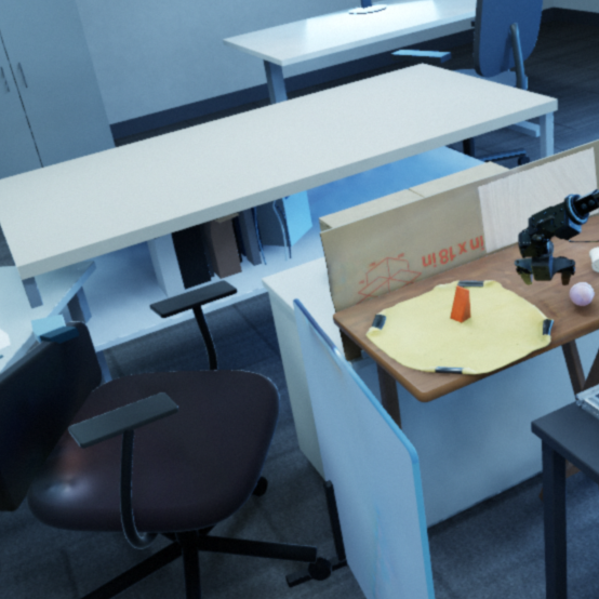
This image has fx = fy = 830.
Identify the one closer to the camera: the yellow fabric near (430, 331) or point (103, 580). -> the yellow fabric near (430, 331)
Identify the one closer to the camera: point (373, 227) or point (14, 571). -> point (373, 227)
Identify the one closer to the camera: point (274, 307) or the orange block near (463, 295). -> the orange block near (463, 295)
